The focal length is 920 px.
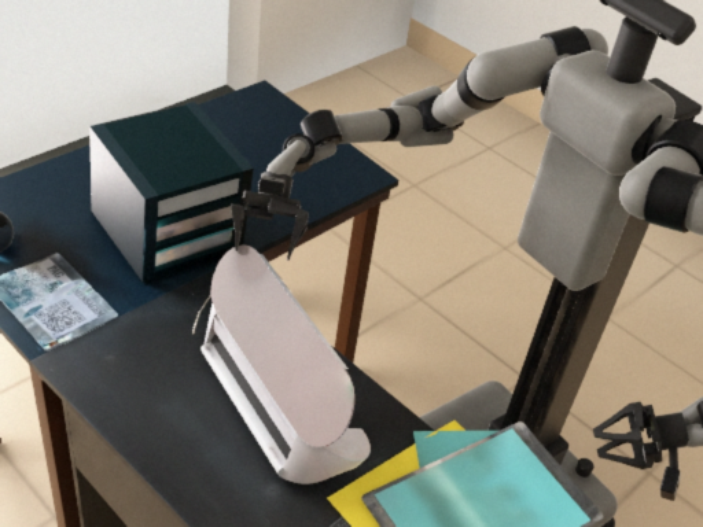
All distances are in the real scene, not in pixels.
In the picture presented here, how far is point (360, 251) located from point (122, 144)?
756 mm

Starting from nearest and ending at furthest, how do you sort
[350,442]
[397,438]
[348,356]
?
[350,442]
[397,438]
[348,356]

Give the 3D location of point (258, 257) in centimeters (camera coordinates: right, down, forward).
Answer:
(-16.0, -1.1, 159.2)

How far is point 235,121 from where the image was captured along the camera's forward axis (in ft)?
7.48

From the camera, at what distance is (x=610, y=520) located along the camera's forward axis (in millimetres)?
2276

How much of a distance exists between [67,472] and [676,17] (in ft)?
4.87

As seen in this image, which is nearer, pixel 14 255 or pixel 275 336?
pixel 275 336

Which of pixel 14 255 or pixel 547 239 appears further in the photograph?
pixel 14 255

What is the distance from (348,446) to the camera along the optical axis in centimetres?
149.1

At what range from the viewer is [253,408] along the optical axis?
62.74 inches

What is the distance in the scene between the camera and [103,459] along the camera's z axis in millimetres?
1727

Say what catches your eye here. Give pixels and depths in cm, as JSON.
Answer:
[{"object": "white cutting machine", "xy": [293, 393], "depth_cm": 148.2}, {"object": "teal cardstock sheet", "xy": [433, 448], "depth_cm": 161.0}, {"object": "yellow cardstock sheet", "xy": [352, 501], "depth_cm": 151.1}]

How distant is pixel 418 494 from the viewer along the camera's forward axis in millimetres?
1530

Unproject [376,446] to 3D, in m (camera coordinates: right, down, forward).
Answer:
(0.044, 0.320, 1.604)

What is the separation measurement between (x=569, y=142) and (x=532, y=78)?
0.13 metres

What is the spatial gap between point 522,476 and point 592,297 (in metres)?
0.44

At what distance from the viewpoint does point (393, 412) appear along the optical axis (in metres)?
1.67

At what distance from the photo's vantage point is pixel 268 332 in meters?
1.54
